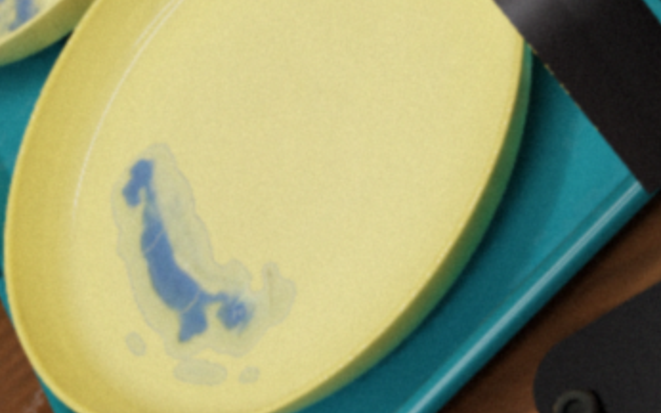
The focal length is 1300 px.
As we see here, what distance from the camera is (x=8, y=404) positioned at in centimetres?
41.6

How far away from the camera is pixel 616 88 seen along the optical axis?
0.482ft

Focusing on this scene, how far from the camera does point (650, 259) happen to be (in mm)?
301

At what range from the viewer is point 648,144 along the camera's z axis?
0.490 feet

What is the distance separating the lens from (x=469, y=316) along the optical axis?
1.050 ft

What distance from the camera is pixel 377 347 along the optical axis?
30.9 centimetres

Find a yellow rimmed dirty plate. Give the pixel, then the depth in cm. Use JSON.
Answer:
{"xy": [251, 144], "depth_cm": 38.6}

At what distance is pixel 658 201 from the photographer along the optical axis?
1.005ft
